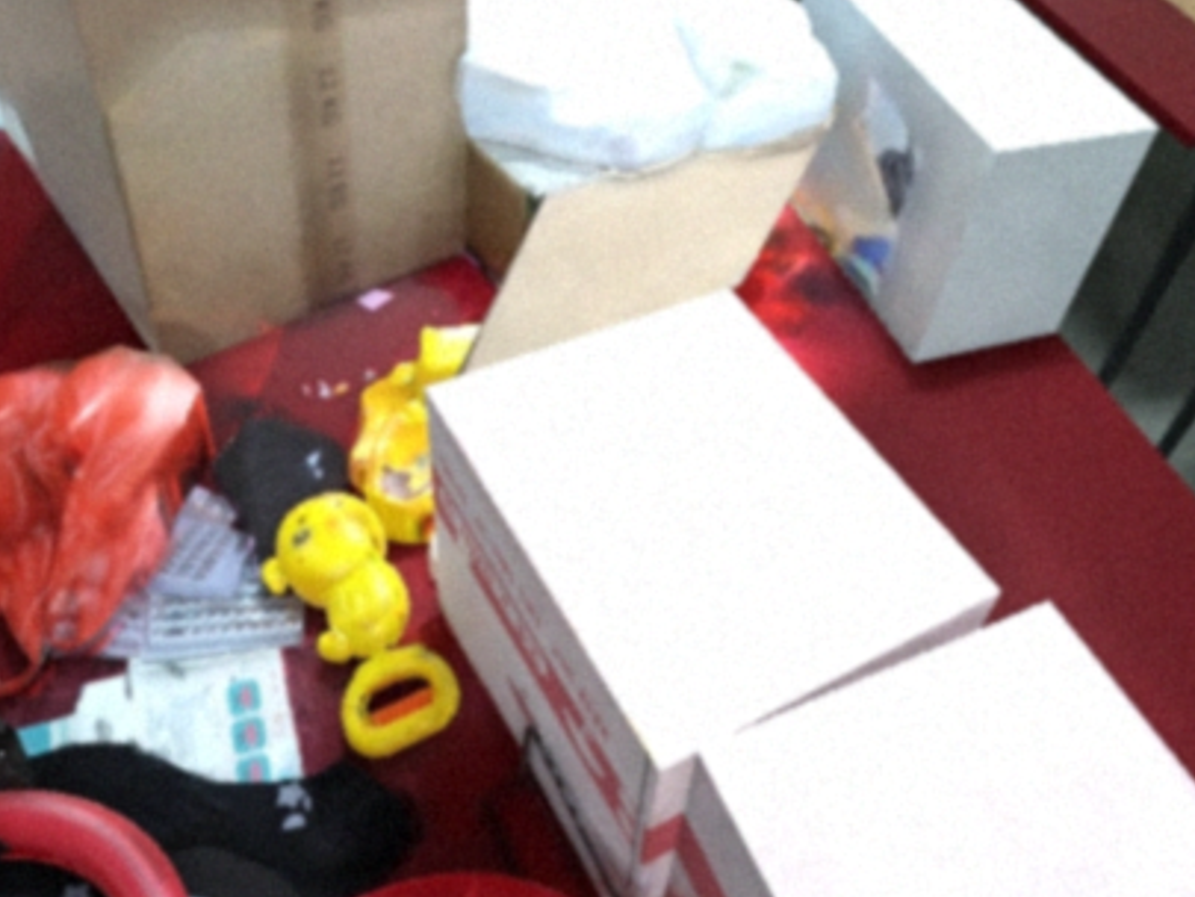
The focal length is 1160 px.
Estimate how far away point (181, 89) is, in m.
1.002
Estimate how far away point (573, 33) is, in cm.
121.0
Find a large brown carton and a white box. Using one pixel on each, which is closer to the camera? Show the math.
Large brown carton: pixel (237, 10), depth ≈ 99.0 cm
White box: pixel (936, 137), depth ≈ 120.7 cm
Comparison: 99.0 < 120.7
Answer: large brown carton
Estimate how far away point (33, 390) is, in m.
1.004
